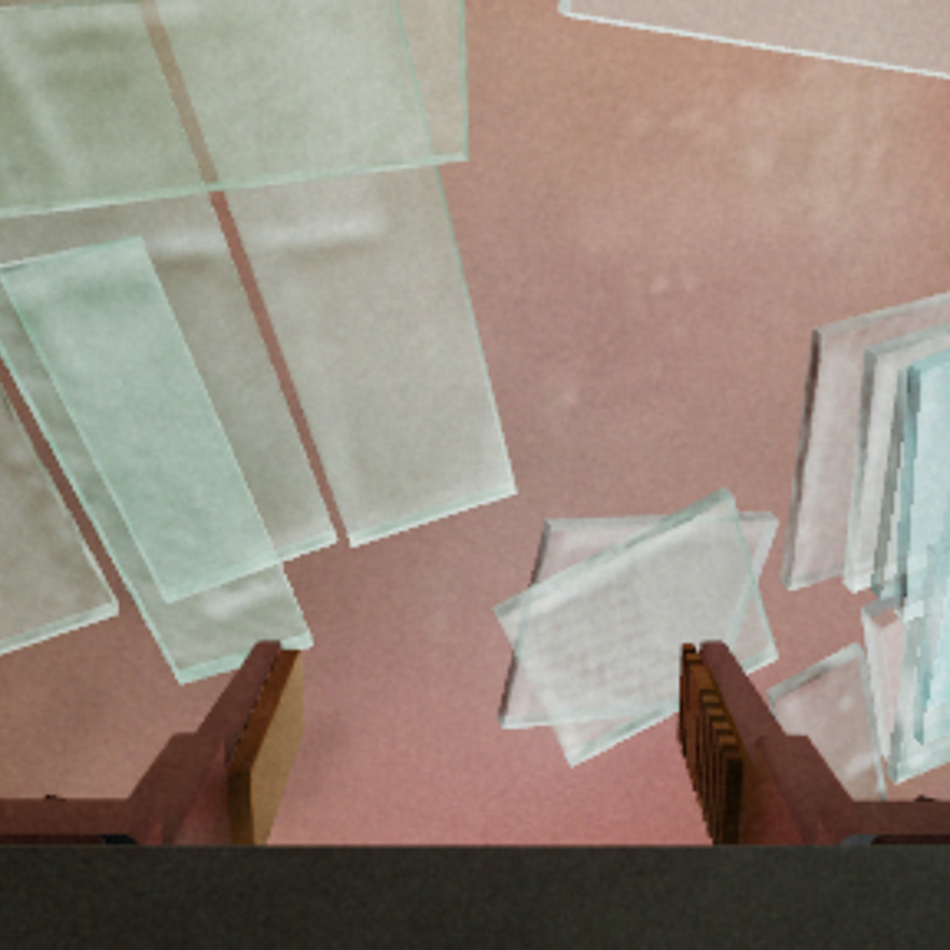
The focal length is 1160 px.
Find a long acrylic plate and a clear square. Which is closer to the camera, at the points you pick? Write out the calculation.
Long acrylic plate: pixel (192, 562), depth ≈ 18.9 cm
Clear square: pixel (605, 641), depth ≈ 22.9 cm
Comparison: 18.9 < 22.9
Closer to the camera: long acrylic plate
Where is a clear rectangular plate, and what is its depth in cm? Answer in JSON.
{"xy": [826, 420], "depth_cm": 22.1}
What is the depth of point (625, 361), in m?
0.20
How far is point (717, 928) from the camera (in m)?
0.09
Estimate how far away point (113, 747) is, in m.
0.22
